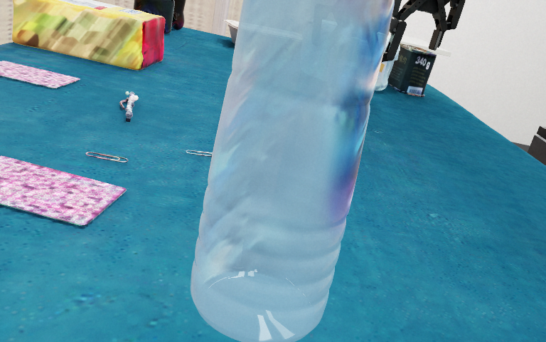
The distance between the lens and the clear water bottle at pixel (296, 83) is 18 centimeters.
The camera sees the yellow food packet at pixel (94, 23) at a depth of 64 centimeters.
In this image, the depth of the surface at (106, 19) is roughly 64 centimeters.
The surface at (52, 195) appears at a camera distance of 30 centimeters.
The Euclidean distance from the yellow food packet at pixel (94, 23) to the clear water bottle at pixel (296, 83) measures 54 centimeters.
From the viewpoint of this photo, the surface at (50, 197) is 30 centimeters away.
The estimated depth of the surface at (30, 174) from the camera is 32 centimeters.
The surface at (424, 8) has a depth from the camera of 96 centimeters.
